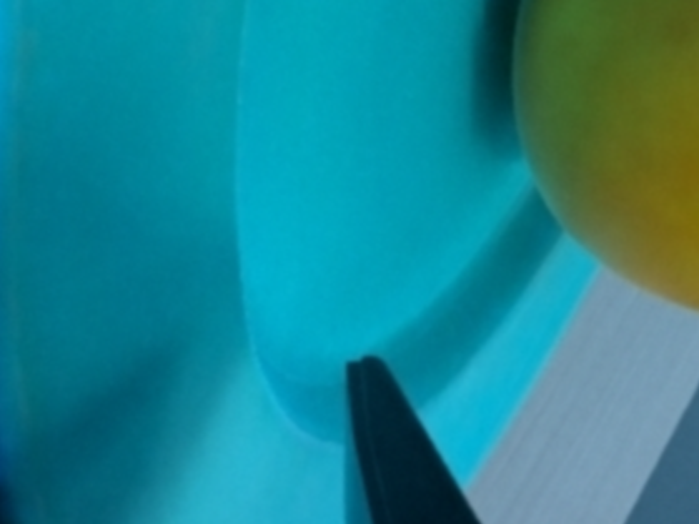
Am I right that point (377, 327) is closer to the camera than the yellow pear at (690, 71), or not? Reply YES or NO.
NO
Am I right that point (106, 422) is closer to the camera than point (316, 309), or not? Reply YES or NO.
YES
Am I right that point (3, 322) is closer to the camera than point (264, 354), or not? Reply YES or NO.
YES
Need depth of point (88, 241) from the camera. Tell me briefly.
About 9cm.
